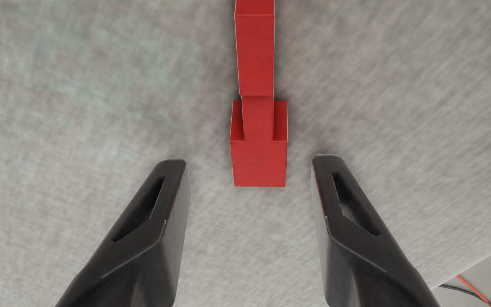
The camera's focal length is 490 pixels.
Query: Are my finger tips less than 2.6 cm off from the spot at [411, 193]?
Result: no
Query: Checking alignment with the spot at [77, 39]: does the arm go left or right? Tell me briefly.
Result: Going by the photo, left.
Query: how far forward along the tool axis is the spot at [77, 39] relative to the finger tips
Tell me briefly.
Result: 0.6 cm more.
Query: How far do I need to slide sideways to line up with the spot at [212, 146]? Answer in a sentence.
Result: I'd say 0.9 cm left.
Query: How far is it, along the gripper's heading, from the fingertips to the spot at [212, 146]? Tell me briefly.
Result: The spot at [212, 146]: 0.8 cm.
